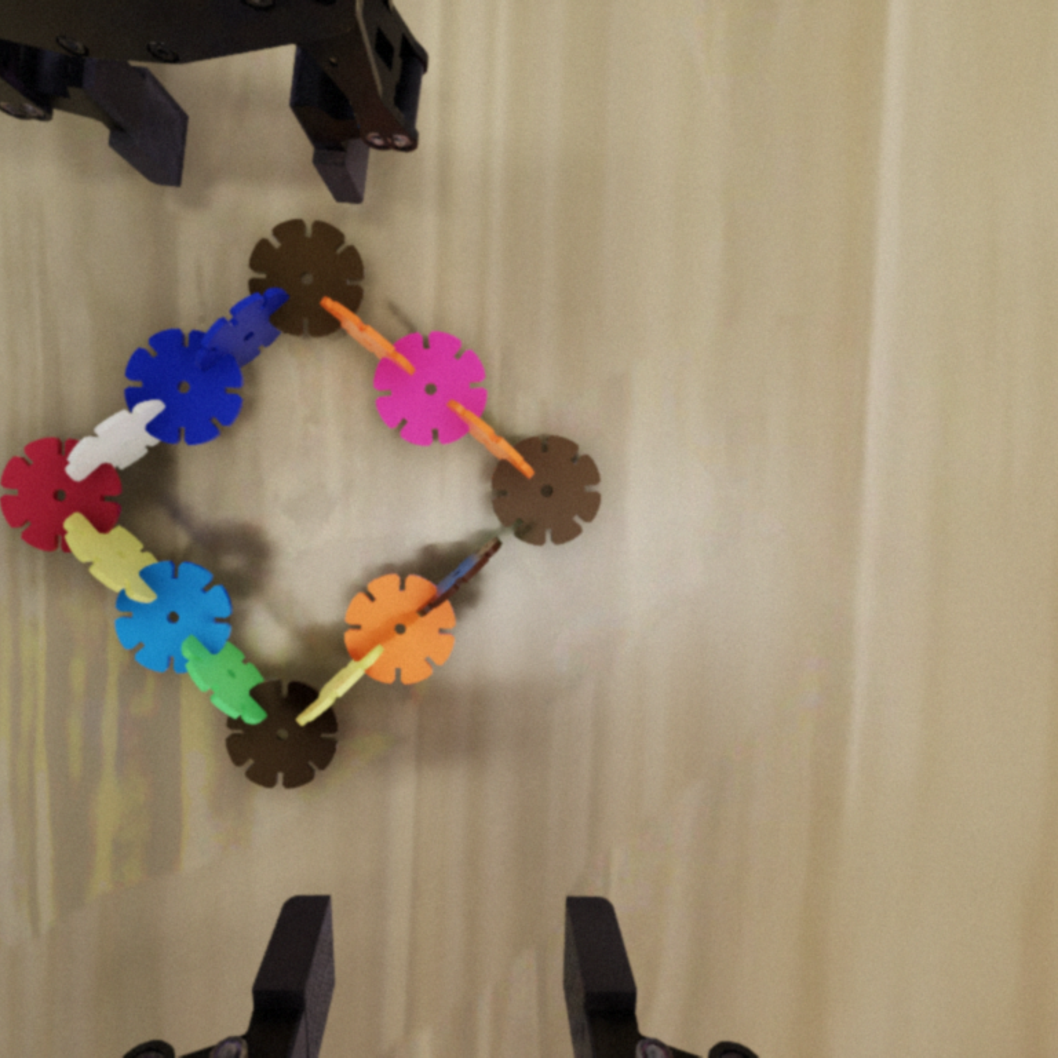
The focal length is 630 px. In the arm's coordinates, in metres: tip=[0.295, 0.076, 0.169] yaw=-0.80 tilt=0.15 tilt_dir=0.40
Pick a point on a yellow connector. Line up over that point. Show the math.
Yellow connector: pixel (353, 674)
Spot straight below the gripper: (441, 735)
Error right in the image ≈ -0.024 m
Error up in the image ≈ 0.030 m
Image right, in the arm's axes = (cos(yaw), sin(yaw)) = (cos(-0.80), sin(-0.80)) = (0.697, -0.717)
Image up, in the arm's axes = (-sin(yaw), cos(yaw)) = (0.717, 0.697)
Move = error right · image right + error up · image up = -0.024 · (0.697, -0.717) + 0.030 · (0.717, 0.697) = (0.005, 0.038) m
New position = tip + move = (0.295, 0.076) + (0.005, 0.038) = (0.300, 0.114) m
Length of the move = √(0.005² + 0.038²) = 0.038 m
Already lined up (within 0.02 m)? 0.038 ≥ 0.02, so no
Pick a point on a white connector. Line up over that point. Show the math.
White connector: pixel (128, 445)
Spot straight below the gripper: (441, 735)
Error right in the image ≈ -0.088 m
Error up in the image ≈ 0.093 m
Image right, in the arm's axes = (cos(yaw), sin(yaw)) = (cos(-0.80), sin(-0.80)) = (0.697, -0.717)
Image up, in the arm's axes = (-sin(yaw), cos(yaw)) = (0.717, 0.697)
Move = error right · image right + error up · image up = -0.088 · (0.697, -0.717) + 0.093 · (0.717, 0.697) = (0.005, 0.128) m
New position = tip + move = (0.295, 0.076) + (0.005, 0.128) = (0.300, 0.204) m
Length of the move = √(0.005² + 0.128²) = 0.128 m
Already lined up (within 0.02 m)? 0.128 ≥ 0.02, so no
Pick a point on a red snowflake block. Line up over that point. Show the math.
Red snowflake block: pixel (86, 496)
Spot straight below the gripper: (441, 735)
Error right in the image ≈ -0.099 m
Error up in the image ≈ 0.078 m
Image right, in the arm's axes = (cos(yaw), sin(yaw)) = (cos(-0.80), sin(-0.80)) = (0.697, -0.717)
Image up, in the arm's axes = (-sin(yaw), cos(yaw)) = (0.717, 0.697)
Move = error right · image right + error up · image up = -0.099 · (0.697, -0.717) + 0.078 · (0.717, 0.697) = (-0.013, 0.125) m
New position = tip + move = (0.295, 0.076) + (-0.013, 0.125) = (0.282, 0.201) m
Length of the move = √((-0.013)² + 0.125²) = 0.126 m
Already lined up (within 0.02 m)? 0.126 ≥ 0.02, so no
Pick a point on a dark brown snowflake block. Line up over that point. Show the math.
Dark brown snowflake block: pixel (295, 750)
Spot straight below the gripper: (441, 735)
Error right in the image ≈ -0.042 m
Error up in the image ≈ 0.004 m
Image right, in the arm's axes = (cos(yaw), sin(yaw)) = (cos(-0.80), sin(-0.80)) = (0.697, -0.717)
Image up, in the arm's axes = (-sin(yaw), cos(yaw)) = (0.717, 0.697)
Move = error right · image right + error up · image up = -0.042 · (0.697, -0.717) + 0.004 · (0.717, 0.697) = (-0.026, 0.033) m
New position = tip + move = (0.295, 0.076) + (-0.026, 0.033) = (0.269, 0.109) m
Length of the move = √((-0.026)² + 0.033²) = 0.042 m
Already lined up (within 0.02 m)? 0.042 ≥ 0.02, so no
